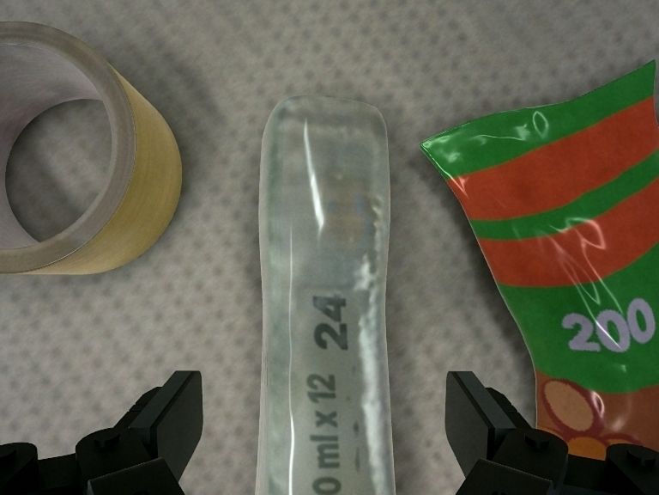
depth of the clear plastic bottle at column 307, row 380:
0.157 m
real distance the clear plastic bottle at column 307, row 380 to the point at column 137, row 430:
0.061 m
distance from camera to the point at column 551, row 308:
0.185 m
estimated depth of the point at column 516, row 113:
0.200 m
deeper object, the point at column 609, row 473 vs the point at column 135, row 150:
The point at column 135, row 150
distance from camera to the point at column 496, row 455:
0.095 m
measured depth of the point at column 137, row 430:
0.108 m
